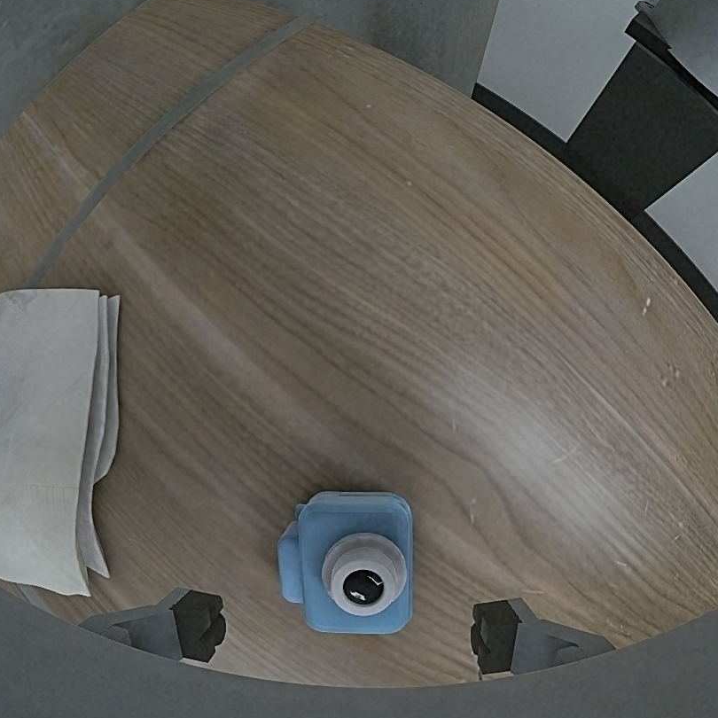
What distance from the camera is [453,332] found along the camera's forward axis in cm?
18.4

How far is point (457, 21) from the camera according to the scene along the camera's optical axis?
686 millimetres

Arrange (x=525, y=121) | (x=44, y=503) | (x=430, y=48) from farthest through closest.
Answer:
1. (x=525, y=121)
2. (x=430, y=48)
3. (x=44, y=503)

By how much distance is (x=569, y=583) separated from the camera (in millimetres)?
165

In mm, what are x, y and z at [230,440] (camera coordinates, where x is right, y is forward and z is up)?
(-64, 182, -40)

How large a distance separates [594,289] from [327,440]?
0.542 ft

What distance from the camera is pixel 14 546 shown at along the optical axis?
14.1 centimetres

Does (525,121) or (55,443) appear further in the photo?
(525,121)

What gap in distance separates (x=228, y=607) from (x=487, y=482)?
15.4 centimetres

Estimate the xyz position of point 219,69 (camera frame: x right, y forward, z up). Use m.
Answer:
(-0.106, 0.214, 0.212)

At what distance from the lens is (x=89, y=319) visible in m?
0.179

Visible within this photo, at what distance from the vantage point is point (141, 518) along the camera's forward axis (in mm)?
178

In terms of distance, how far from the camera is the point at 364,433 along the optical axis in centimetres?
18.0

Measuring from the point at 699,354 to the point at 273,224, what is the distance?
27.2cm

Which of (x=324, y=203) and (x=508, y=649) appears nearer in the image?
(x=508, y=649)

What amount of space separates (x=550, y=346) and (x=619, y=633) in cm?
19.2

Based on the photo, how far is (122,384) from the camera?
0.616ft
